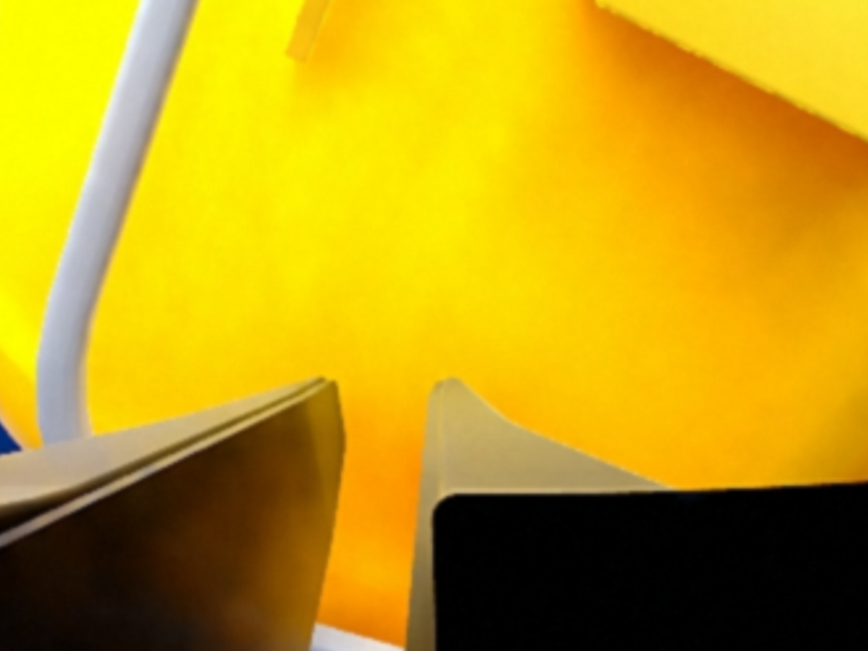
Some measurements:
Query: Are you pointing at point (287, 295) closely enough that the miss is under 4cm?
A) Yes
B) No
Result: A
Query: Along the approach vector, what's the offset from the TCP to point (287, 295)? Use cm.
Result: 0.9cm
